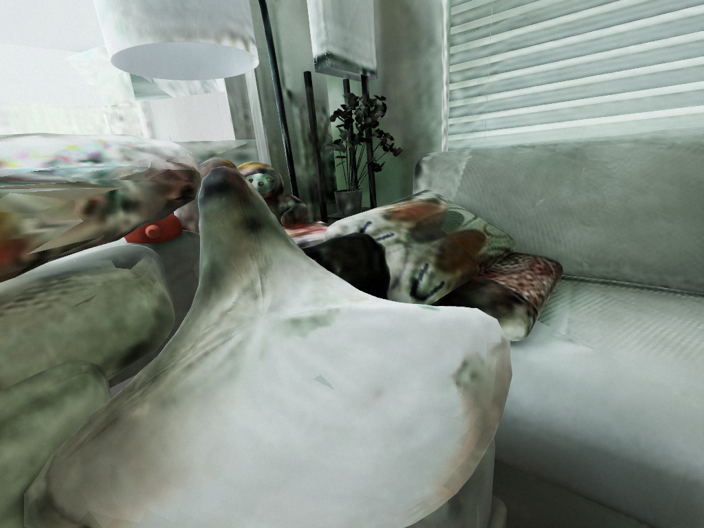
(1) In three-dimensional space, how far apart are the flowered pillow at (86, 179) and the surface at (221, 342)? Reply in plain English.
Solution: They're about 0.267 metres apart.
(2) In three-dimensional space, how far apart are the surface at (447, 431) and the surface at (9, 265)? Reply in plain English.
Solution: They're about 0.453 metres apart.
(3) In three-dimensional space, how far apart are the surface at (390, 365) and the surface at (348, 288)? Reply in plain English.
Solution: They're about 0.095 metres apart.
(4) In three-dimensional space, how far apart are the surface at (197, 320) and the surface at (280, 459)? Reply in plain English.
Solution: They're about 0.155 metres apart.
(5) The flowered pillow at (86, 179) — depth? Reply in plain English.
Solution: The flowered pillow at (86, 179) sits about 0.388 metres away.
